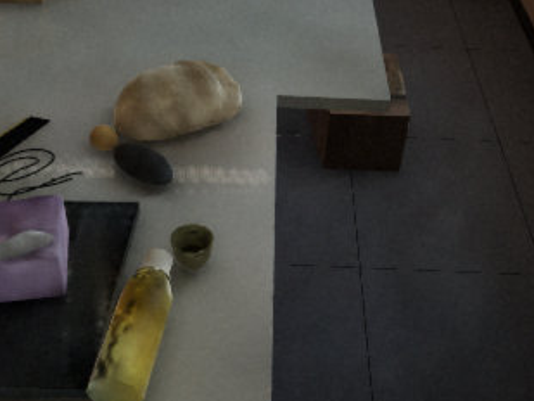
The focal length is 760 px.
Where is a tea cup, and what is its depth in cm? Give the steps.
Location: (187, 246)
Endpoints: (171, 248), (212, 248)
Span in the image = 212 - 171 = 41 px
Physical span ~ 5.0 cm
Depth = focal length * physical span / span in the image = 760 * 5.0 / 41 = 92.7 cm
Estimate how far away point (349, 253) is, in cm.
206.4
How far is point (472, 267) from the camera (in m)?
2.045
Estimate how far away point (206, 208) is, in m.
1.064
